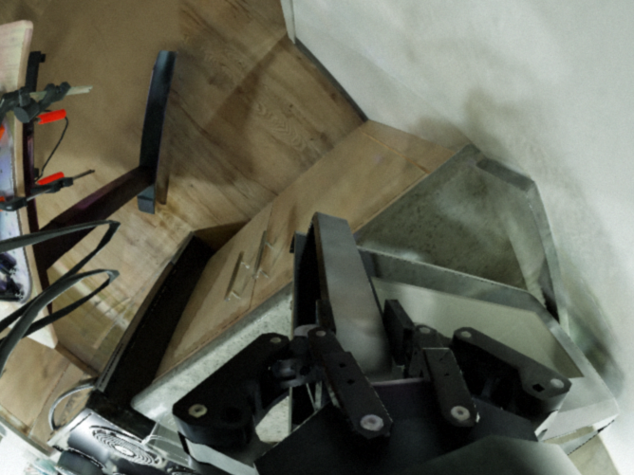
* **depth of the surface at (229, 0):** 87.3 cm
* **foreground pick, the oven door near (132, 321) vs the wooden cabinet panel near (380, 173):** The wooden cabinet panel
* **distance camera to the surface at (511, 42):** 14.0 cm
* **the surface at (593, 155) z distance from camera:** 13.5 cm
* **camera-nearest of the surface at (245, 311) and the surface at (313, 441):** The surface at (313, 441)
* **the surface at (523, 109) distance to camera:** 18.6 cm
